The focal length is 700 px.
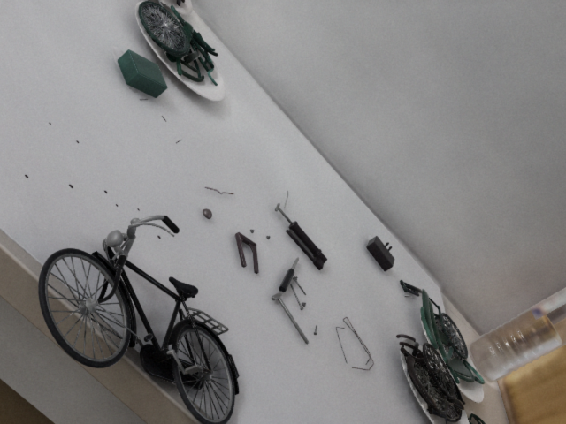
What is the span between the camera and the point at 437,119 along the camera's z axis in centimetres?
97.5

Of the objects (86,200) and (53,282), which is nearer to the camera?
(53,282)

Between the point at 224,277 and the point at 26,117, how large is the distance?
0.652ft

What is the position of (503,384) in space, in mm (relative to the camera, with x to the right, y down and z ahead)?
(327, 256, 1036)

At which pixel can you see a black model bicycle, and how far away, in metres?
[178, 368], 0.425 metres

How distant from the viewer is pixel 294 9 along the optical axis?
0.922 meters

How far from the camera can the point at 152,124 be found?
630 millimetres

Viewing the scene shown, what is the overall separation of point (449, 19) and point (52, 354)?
86.6cm

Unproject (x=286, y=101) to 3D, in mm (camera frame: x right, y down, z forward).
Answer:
(6, -156, 981)

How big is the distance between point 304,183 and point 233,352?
38.8cm

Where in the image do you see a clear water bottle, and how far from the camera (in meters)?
(561, 310), 0.951 meters

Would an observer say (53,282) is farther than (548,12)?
No

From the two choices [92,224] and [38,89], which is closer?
[92,224]

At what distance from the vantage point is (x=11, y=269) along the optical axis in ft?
1.305

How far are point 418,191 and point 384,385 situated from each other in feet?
1.301

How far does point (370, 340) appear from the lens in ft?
2.442

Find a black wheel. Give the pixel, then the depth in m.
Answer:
(428,344), 0.795 m

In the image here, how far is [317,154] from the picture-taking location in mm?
994

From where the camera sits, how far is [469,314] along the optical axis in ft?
3.668

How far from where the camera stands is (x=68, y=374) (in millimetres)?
1247
